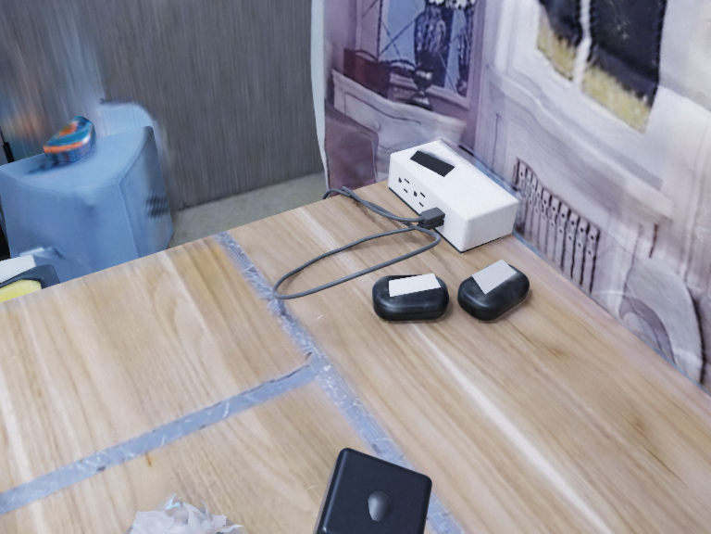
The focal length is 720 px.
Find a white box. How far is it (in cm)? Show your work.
Location: (427, 175)
Endpoints: (404, 150), (500, 237)
Size in the image = √((500 - 404)² + (237 - 150)²) = 130 px
True size ≈ 14.9 cm
Depth = focal length × true size / size in the image = 720 × 14.9 / 130 = 82.5 cm
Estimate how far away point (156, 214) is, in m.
1.934
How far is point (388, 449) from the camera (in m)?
0.568
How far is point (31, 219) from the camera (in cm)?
172.7
